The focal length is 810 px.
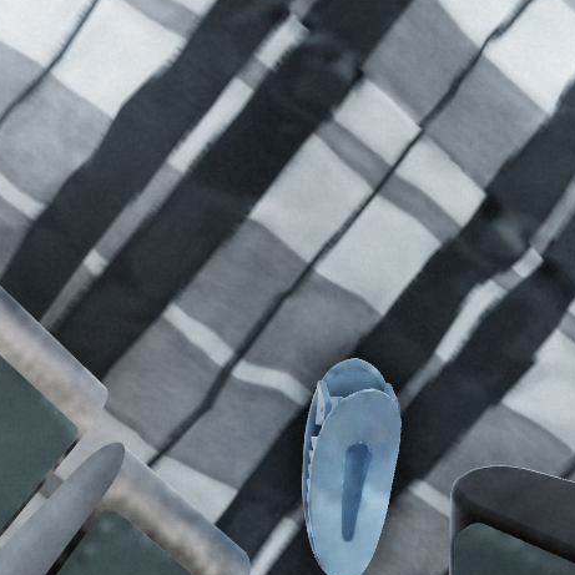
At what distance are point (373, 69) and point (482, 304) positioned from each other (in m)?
0.050

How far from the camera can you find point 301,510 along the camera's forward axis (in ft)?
0.535

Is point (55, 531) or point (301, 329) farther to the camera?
point (301, 329)

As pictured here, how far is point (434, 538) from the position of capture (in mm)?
160

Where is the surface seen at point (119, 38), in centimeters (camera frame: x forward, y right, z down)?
(14.4, -3.0, -4.5)

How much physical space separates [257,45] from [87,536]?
3.35 inches

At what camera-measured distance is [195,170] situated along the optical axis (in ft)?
0.458

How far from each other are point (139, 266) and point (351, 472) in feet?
0.170

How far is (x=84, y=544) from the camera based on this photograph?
9.5cm

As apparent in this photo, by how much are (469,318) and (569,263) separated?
0.070 feet

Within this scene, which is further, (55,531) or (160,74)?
(160,74)

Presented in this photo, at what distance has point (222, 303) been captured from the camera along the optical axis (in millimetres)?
145

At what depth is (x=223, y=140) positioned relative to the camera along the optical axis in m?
0.139

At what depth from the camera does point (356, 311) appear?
15.3 centimetres

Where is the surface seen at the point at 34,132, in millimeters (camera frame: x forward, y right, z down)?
(143, -45, -27)

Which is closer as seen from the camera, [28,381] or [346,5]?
[28,381]

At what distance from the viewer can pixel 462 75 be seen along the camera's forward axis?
0.148 m
